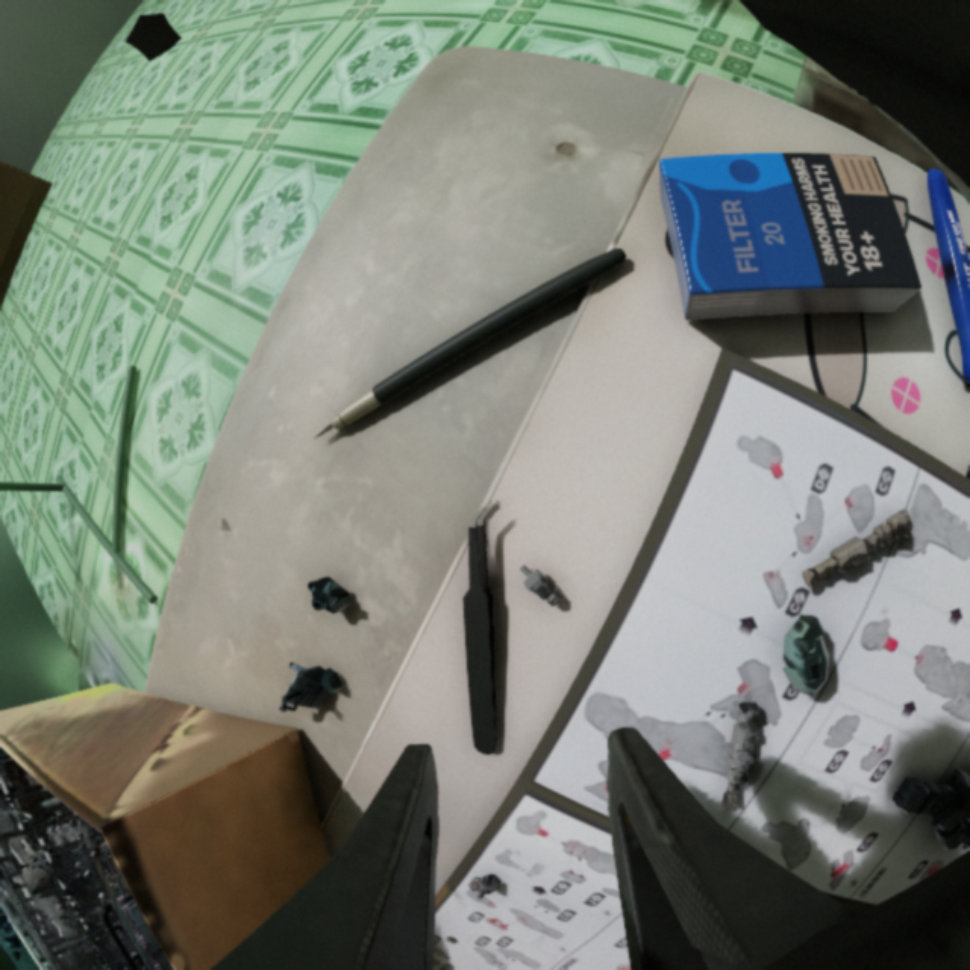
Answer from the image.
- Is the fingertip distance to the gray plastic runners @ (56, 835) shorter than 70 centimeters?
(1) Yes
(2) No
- 1
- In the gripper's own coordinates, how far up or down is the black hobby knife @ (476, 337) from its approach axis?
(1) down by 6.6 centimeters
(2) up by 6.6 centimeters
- 2
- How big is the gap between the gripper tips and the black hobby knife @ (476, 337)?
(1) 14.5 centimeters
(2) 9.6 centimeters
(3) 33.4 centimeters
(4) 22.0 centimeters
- 1
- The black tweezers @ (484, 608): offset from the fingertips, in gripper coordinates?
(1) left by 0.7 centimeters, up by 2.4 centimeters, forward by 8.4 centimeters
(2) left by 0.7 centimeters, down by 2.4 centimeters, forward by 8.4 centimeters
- 2
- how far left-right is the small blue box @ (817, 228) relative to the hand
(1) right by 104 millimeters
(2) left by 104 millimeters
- 1
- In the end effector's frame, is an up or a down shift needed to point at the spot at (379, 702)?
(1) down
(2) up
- 1
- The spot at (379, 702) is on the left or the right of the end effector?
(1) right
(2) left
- 2
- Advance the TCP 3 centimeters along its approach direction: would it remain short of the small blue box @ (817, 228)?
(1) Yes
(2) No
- 1
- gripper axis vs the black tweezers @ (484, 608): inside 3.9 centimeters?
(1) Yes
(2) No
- 1
